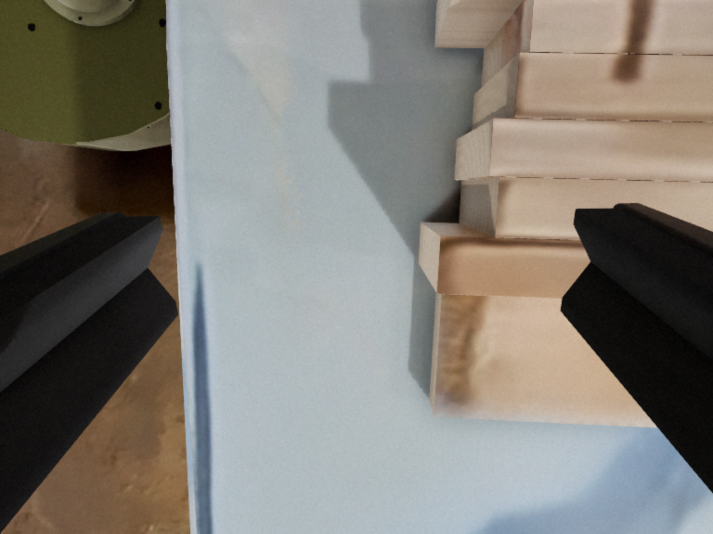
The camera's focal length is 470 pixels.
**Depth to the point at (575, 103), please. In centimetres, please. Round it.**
The depth of the point at (575, 103) is 15 centimeters.

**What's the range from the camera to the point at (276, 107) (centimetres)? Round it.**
Along the camera's viewing axis, the point at (276, 107) is 21 centimeters out.

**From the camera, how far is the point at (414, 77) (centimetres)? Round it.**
The distance from the camera to the point at (414, 77) comes out to 21 centimeters.

